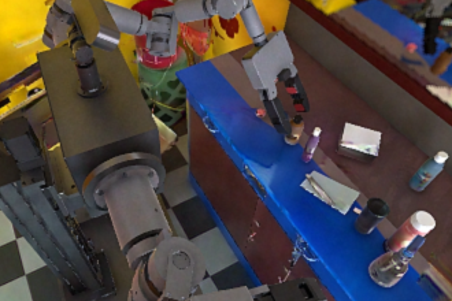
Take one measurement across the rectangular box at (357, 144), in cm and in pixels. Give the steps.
True span ≈ 11.3 cm
Edge pixels: (354, 158), (363, 127)
Span in the image = sqrt((363 - 354)^2 + (158 - 127)^2) = 32 px
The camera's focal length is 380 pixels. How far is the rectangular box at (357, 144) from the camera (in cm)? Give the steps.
Depth = focal length * true span / span in the image = 380 * 11.3 / 32 = 134.2 cm
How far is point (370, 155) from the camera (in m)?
1.243
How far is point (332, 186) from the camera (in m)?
1.216
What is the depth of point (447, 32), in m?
1.074
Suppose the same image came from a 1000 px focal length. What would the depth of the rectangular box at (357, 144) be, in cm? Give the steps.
Depth = focal length * true span / span in the image = 1000 * 11.3 / 32 = 353.1 cm
